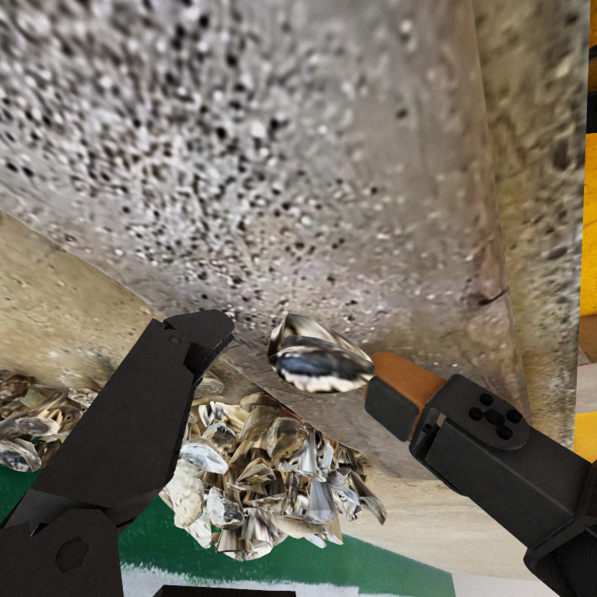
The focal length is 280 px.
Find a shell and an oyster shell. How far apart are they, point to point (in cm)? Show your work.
Shell: at (250, 431), depth ≈ 22.9 cm
Oyster shell: at (297, 351), depth ≈ 11.9 cm
Offset across the image ≈ 9.5 cm
Depth offset = 22.9 − 11.9 = 11.0 cm
Total distance = √(offset across the image² + depth offset²) = √(9.5² + 11.0²) = 14.5 cm
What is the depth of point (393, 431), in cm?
11.4
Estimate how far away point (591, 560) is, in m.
0.076
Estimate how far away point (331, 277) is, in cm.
10.8
